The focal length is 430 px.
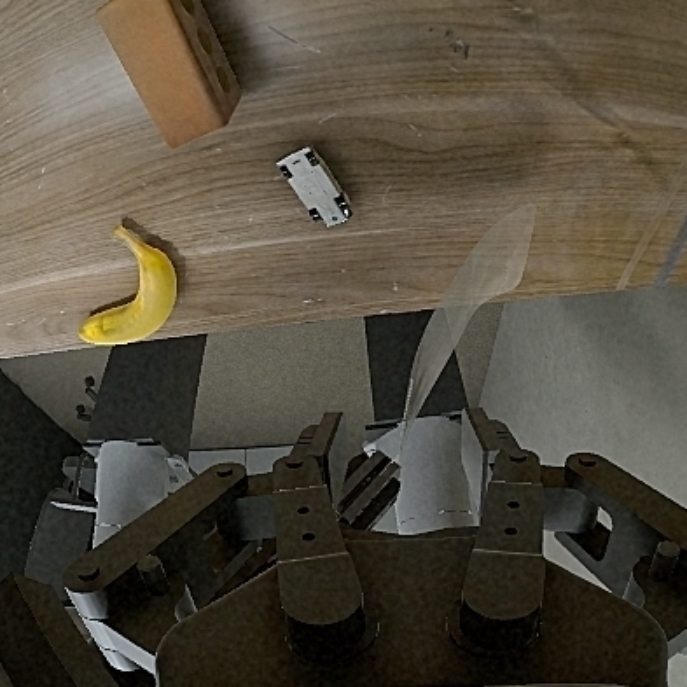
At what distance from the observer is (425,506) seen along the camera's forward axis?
547mm

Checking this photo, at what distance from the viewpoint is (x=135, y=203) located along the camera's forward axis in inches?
12.34

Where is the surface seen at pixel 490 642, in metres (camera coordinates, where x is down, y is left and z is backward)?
(0.043, -0.020, -0.049)

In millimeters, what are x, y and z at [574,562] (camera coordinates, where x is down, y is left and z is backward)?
(733, -739, -1155)

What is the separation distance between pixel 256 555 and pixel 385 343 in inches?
21.76

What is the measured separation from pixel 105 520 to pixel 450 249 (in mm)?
631

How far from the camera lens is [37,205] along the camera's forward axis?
30.1cm

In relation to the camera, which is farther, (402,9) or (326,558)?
(402,9)

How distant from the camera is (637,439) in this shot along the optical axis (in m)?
0.804

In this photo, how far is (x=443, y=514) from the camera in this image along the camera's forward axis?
1.753 ft

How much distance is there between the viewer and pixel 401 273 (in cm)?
39.0

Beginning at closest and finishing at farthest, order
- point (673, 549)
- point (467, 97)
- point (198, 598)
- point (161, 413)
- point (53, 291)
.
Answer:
point (673, 549) < point (198, 598) < point (467, 97) < point (53, 291) < point (161, 413)

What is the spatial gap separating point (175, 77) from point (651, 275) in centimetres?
49.0

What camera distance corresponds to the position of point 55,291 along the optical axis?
38.1cm

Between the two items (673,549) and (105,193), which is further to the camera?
(105,193)

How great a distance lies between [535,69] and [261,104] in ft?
0.628

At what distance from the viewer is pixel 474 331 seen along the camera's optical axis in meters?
1.854

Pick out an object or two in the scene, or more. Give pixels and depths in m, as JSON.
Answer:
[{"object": "orange-brown brick", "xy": [200, 90], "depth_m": 0.199}, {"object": "yellow banana", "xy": [161, 299], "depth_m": 0.356}]
